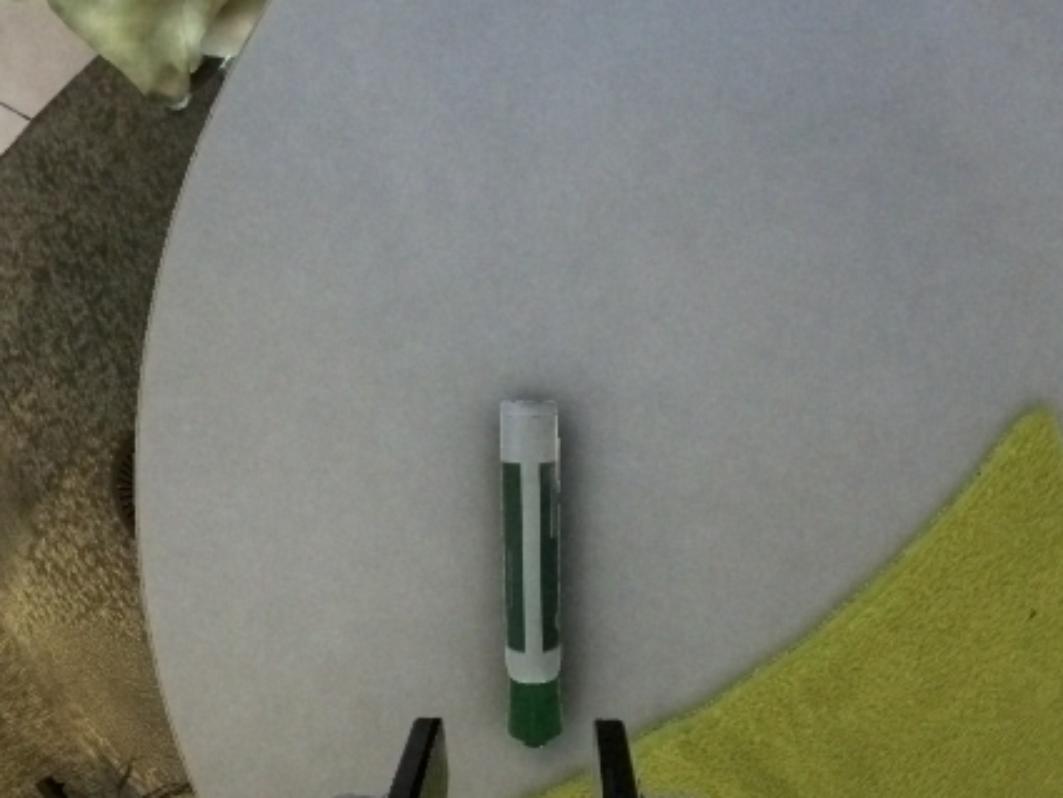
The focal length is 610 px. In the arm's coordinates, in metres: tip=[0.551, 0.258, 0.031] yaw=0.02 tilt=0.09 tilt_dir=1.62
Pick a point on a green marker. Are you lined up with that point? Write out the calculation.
Green marker: pixel (523, 446)
Going straight down, the gripper lands at: (526, 650)
Gap right in the picture ≈ 0.000 m
Gap up in the picture ≈ 0.066 m
Picture right, in the arm's axes = (cos(yaw), sin(yaw)) = (cos(0.02), sin(0.02)) = (1.000, 0.020)
Picture up, in the arm's axes = (-sin(yaw), cos(yaw)) = (-0.020, 1.000)
Move = gap right × picture right + gap up × picture up = 0.000 × (1.000, 0.020) + 0.066 × (-0.020, 1.000) = (-0.001, 0.066) m
New position = tip + move = (0.551, 0.258) + (-0.001, 0.066) = (0.550, 0.324) m
Distance to move = √((-0.001)² + 0.066²) = 0.066 m
Lined up (within 0.02 m)? 0.066 ≥ 0.02, so no
